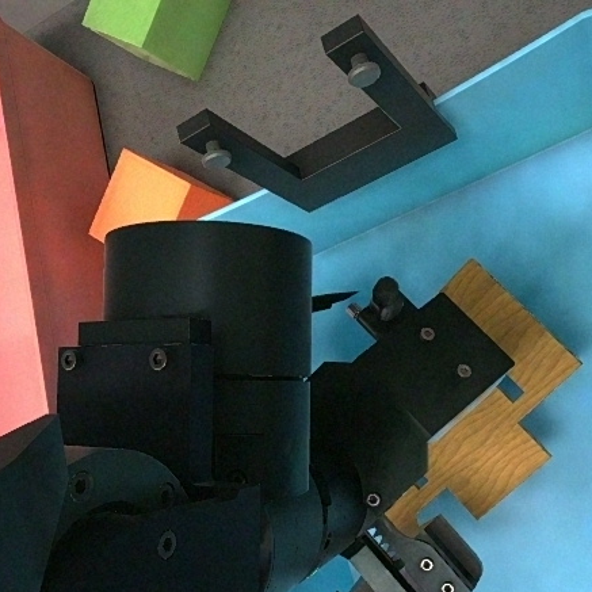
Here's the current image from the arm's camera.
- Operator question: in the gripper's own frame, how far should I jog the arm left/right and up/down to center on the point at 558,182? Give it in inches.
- right by 5.0 in; down by 1.0 in
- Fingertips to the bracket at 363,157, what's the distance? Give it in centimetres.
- about 26.2 cm
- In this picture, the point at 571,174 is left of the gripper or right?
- right
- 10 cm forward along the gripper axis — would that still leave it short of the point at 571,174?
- yes
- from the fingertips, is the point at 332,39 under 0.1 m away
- no
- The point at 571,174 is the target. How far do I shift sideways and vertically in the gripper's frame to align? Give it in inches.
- right by 5.2 in; down by 0.9 in
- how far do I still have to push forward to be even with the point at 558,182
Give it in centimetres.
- about 31.1 cm
